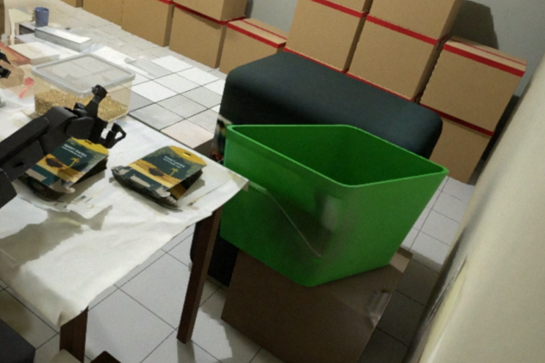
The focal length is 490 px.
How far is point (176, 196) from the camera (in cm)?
136.3
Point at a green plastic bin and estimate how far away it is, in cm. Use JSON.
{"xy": [350, 211], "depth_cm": 149.1}
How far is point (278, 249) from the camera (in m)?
1.645
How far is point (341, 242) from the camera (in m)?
1.580
